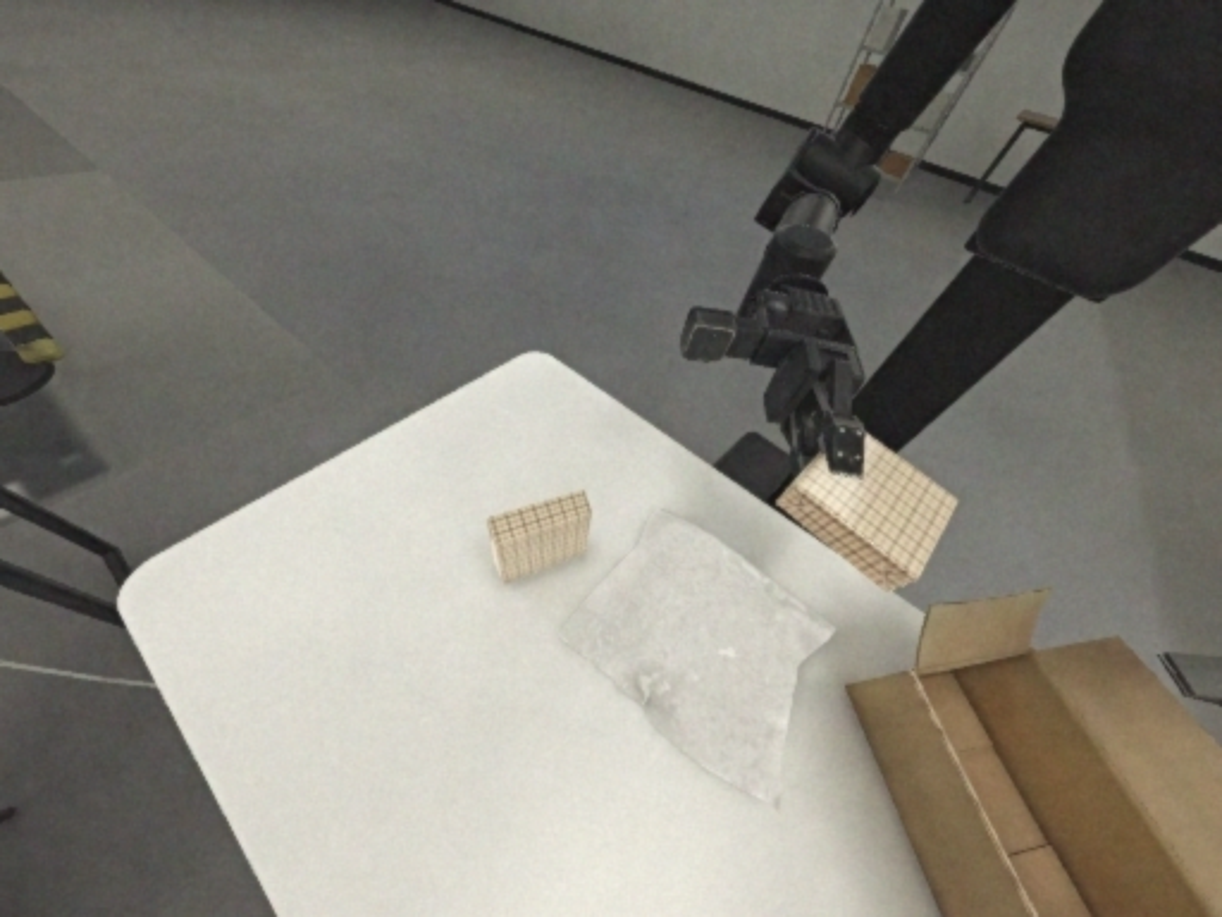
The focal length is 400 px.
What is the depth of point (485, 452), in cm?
56.2
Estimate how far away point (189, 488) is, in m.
1.275
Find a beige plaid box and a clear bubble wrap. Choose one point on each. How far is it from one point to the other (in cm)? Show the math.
Beige plaid box: pixel (557, 533), depth: about 40.9 cm
Clear bubble wrap: pixel (714, 691), depth: about 40.7 cm
Gap in the image plane: about 22.9 cm
Depth gap = 40.9 - 40.7 = 0.2 cm
Total distance = sqrt(gap in the image plane^2 + depth gap^2) = sqrt(22.9^2 + 0.2^2) = 22.9 cm
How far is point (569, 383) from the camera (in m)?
0.671
